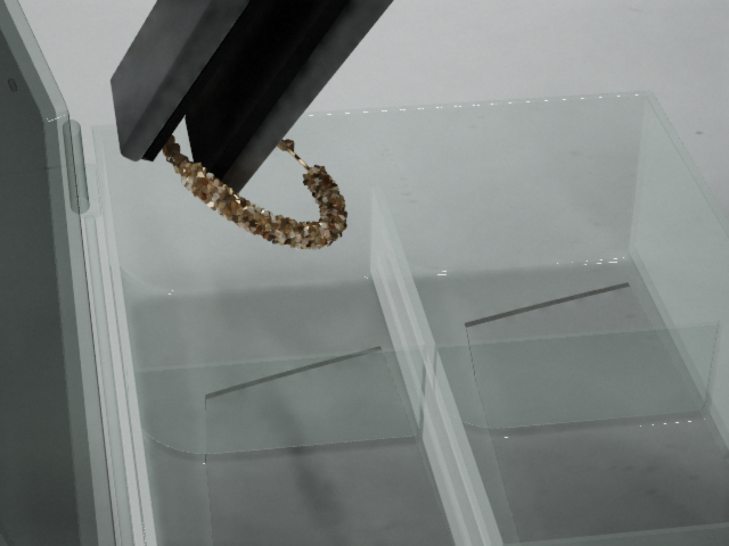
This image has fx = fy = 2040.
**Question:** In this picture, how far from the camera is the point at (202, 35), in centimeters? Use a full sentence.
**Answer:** In camera coordinates, the point at (202, 35) has a depth of 37.0 cm.

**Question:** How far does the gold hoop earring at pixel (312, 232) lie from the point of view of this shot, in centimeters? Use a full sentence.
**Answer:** In camera coordinates, the gold hoop earring at pixel (312, 232) has a depth of 39.1 cm.

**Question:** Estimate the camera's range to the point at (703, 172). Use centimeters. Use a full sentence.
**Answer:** From the look of it, the point at (703, 172) is 50.1 cm from the camera.

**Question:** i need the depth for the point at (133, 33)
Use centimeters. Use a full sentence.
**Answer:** From the look of it, the point at (133, 33) is 55.3 cm from the camera.

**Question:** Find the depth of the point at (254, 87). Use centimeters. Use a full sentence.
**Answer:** From where the picture was taken, the point at (254, 87) is about 38.5 cm away.

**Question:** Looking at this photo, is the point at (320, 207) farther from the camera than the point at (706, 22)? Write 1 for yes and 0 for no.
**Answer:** 0

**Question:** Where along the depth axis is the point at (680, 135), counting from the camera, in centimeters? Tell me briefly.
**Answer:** The depth of the point at (680, 135) is 51.5 cm.

